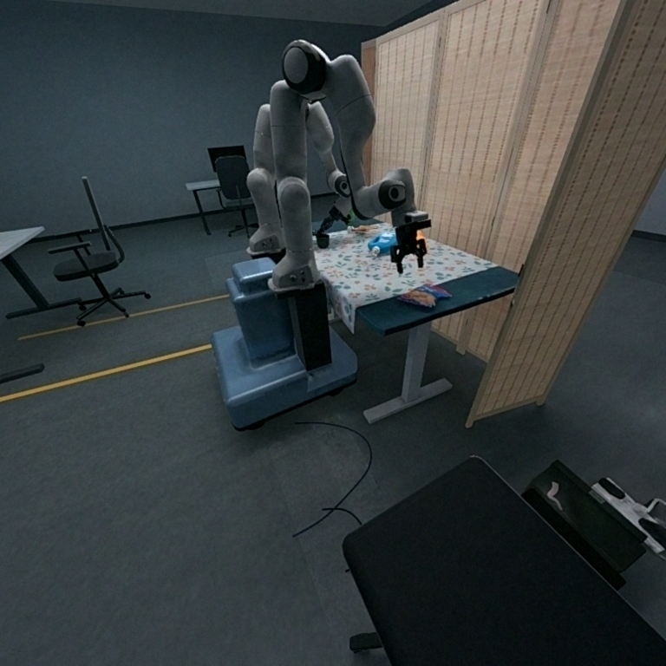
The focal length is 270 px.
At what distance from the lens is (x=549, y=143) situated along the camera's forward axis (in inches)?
43.75

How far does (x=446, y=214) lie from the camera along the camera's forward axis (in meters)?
1.599

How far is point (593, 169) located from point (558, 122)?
456mm

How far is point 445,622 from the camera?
0.543 m

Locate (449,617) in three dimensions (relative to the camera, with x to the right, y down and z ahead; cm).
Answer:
(23.3, 57.0, 54.7)

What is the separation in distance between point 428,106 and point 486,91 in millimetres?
322

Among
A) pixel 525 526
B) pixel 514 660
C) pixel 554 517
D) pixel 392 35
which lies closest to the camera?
pixel 514 660

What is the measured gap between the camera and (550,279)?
99.8 cm

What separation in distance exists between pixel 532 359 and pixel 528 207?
2.276ft

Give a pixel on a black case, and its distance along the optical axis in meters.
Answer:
[602,519], 0.934 meters

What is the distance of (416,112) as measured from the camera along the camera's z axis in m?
1.527

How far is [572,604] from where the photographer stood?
0.551 metres

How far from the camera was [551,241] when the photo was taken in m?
0.893

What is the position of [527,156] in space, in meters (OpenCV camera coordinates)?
(0.841, -0.763, 1.182)

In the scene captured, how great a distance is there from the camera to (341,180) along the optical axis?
140.3 cm

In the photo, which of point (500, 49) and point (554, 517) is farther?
point (500, 49)

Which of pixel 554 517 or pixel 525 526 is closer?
pixel 525 526

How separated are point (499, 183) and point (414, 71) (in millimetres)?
779
